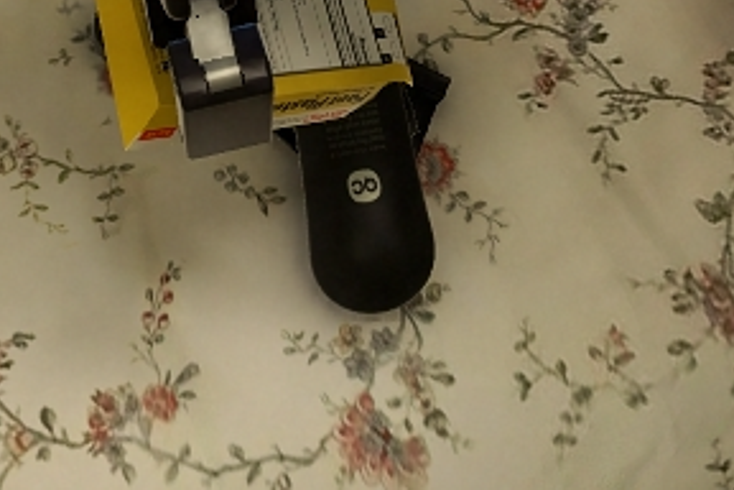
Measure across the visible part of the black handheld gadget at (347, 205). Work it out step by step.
Real size ~ 4.9 cm
Endpoints: (305, 215), (422, 189)
Apparent size = sqrt((422 - 305)**2 + (215 - 189)**2) = 120 px
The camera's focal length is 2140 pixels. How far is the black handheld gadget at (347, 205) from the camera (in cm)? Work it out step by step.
Distance from the camera = focal length * real size / apparent size = 2140 * 4.9 / 120 = 87.4 cm
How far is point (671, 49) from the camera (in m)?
0.97
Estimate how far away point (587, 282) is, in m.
0.92
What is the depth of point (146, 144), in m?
0.70
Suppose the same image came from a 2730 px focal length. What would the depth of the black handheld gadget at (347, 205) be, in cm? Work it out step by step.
Distance from the camera = focal length * real size / apparent size = 2730 * 4.9 / 120 = 111.5 cm
